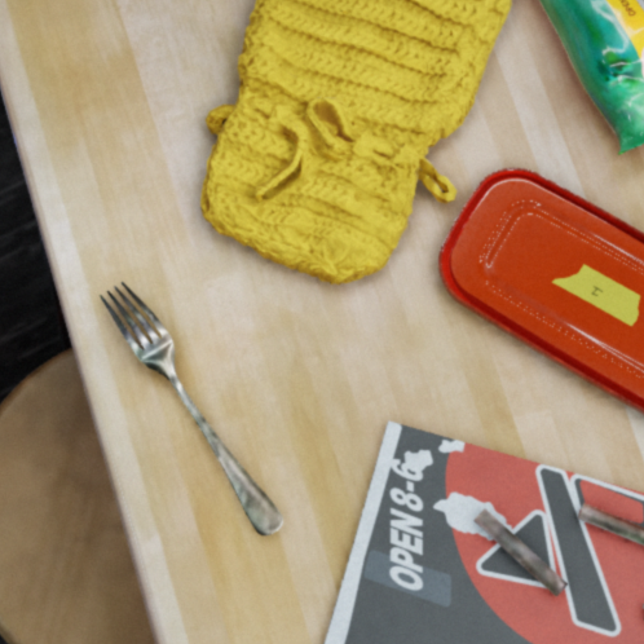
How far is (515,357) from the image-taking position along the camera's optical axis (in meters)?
1.08

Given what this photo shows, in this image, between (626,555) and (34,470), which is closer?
(626,555)

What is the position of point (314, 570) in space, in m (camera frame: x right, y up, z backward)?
(-0.005, -0.168, -1.022)

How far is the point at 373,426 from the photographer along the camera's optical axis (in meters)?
1.05

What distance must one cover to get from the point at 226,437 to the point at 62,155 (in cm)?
23.6

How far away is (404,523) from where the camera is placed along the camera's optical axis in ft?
3.39

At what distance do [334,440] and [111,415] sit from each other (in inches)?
6.05

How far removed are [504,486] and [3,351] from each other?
1130 mm

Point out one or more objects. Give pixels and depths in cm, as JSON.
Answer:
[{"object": "red tub lid", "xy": [617, 323], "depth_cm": 108.1}, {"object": "metal fork", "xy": [260, 506], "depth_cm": 102.5}]

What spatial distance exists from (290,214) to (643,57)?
282 mm

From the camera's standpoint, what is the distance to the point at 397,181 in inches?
42.73

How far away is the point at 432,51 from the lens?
3.672 feet

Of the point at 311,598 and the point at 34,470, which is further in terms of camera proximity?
the point at 34,470

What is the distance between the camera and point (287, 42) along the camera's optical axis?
110.6 cm

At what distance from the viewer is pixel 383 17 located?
1118 mm

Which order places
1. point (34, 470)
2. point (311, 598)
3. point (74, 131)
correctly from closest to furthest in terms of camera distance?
point (311, 598) → point (74, 131) → point (34, 470)

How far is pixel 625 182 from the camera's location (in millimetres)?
1127

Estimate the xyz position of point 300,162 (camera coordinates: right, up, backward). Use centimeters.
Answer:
(-1.5, 11.3, -108.0)
